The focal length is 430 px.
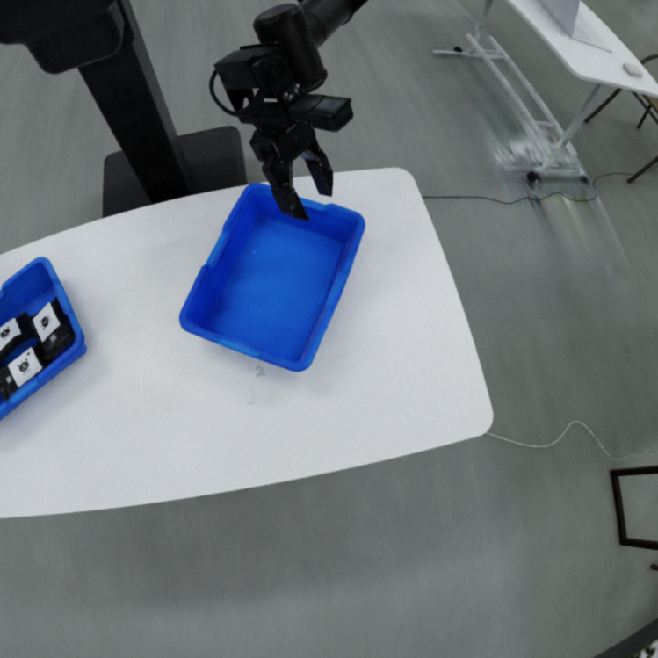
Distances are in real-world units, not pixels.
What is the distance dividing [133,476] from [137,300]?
0.333 metres

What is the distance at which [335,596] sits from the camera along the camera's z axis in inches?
49.23

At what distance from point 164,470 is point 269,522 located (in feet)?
2.573

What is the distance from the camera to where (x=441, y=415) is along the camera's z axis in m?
0.730

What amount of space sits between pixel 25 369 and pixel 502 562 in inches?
63.28

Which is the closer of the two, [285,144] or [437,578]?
[285,144]

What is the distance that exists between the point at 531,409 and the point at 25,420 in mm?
1636

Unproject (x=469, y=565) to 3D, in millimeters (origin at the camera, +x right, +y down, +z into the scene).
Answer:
(529, 834, 1313)

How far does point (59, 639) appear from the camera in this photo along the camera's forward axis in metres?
1.075

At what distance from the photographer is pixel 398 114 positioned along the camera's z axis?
198.0cm

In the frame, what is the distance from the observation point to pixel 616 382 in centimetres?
158.9

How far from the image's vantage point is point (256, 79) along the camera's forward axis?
46.9 cm

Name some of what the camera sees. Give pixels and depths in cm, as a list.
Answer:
- black package (58, 328): 69.0 cm
- blue bin (272, 287): 78.4 cm

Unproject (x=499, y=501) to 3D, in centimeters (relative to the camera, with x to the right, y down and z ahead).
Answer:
(64.4, 61.8, 139.7)

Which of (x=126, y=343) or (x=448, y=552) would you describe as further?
(x=448, y=552)

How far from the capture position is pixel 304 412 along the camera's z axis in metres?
0.714

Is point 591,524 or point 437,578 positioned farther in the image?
point 591,524

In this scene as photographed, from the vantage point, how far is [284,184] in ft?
1.949
